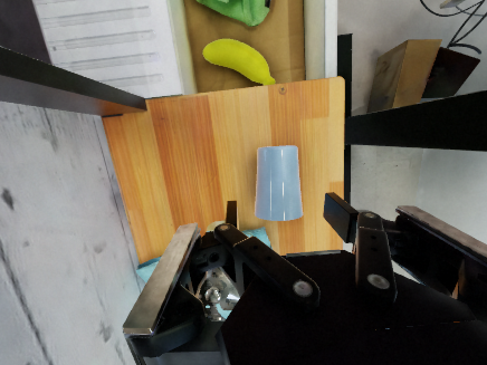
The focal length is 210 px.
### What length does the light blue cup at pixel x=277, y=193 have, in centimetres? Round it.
That's around 7cm.

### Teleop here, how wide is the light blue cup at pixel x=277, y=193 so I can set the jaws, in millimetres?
Looks like 40mm.

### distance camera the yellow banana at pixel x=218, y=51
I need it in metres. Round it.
0.25m.

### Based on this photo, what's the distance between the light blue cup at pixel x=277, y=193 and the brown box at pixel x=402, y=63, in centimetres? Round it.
They're about 69cm apart.

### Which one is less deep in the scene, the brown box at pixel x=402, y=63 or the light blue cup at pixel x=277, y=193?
That would be the light blue cup.

